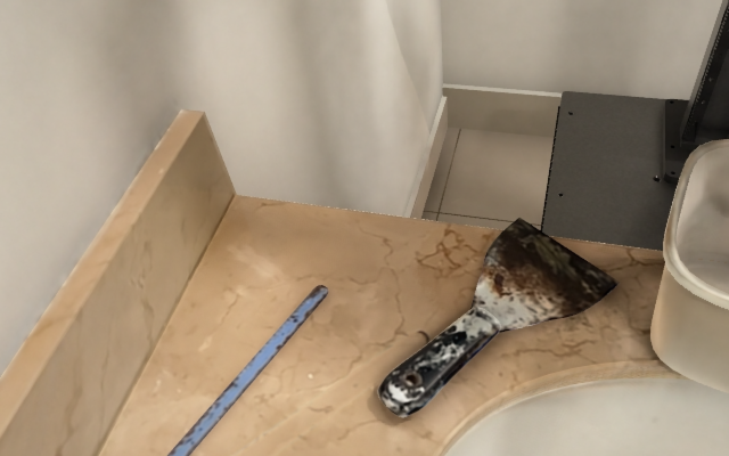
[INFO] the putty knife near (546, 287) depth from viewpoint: 50.5 centimeters
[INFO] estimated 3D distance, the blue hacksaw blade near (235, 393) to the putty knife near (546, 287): 24.7 centimeters
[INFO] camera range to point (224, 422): 46.9 centimeters
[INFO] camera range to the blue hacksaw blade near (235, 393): 48.0 centimeters
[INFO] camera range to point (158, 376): 49.9 centimeters
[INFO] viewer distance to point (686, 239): 49.1 centimeters
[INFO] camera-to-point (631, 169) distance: 106.1 centimeters
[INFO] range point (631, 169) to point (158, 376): 83.9 centimeters
